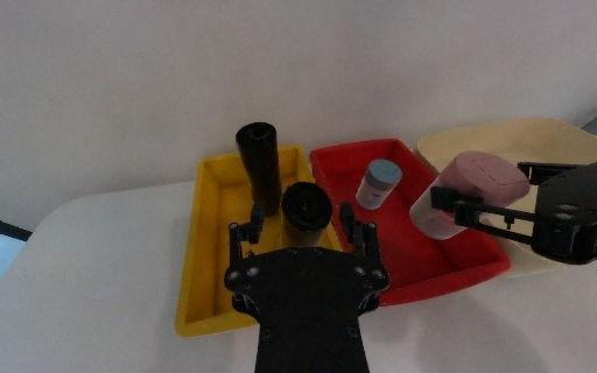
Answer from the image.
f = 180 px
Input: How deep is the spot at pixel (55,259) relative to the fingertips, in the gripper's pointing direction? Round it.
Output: 5 cm along the approach axis.
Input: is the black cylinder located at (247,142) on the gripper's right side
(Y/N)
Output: N.
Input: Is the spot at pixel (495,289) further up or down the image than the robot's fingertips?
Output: In the image, the spot at pixel (495,289) appears further down.
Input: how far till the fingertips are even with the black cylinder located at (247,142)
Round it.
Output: Something like 6 cm.
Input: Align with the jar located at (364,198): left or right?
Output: Right, I think.
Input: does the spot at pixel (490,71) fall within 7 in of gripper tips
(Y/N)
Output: N.
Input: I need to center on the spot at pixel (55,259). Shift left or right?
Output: Left.
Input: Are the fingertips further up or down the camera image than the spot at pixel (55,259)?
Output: The fingertips are further up in the camera image.
